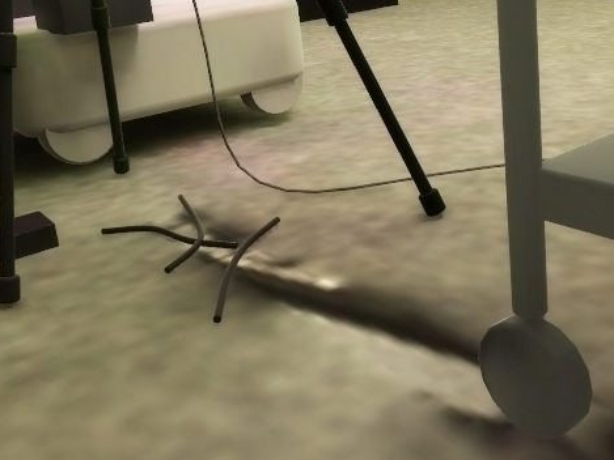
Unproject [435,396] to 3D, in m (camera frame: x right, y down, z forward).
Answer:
(0.096, 0.120, 0.573)

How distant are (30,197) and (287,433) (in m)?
0.75

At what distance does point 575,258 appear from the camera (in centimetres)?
75.2

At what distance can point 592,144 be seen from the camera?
0.48 m

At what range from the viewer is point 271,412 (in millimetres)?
583

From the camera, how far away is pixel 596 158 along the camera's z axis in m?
0.45

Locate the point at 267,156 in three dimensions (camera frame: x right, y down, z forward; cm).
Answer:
(-6.3, -12.4, 122.7)

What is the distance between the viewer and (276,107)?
1.41 meters

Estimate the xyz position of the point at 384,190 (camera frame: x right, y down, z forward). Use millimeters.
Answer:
(105, -56, 1007)

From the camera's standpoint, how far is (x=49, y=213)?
1080 millimetres

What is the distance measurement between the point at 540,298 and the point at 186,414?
28.0 centimetres

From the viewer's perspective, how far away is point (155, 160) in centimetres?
128.3

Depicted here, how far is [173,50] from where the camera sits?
49.50 inches

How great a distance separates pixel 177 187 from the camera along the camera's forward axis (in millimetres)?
1125
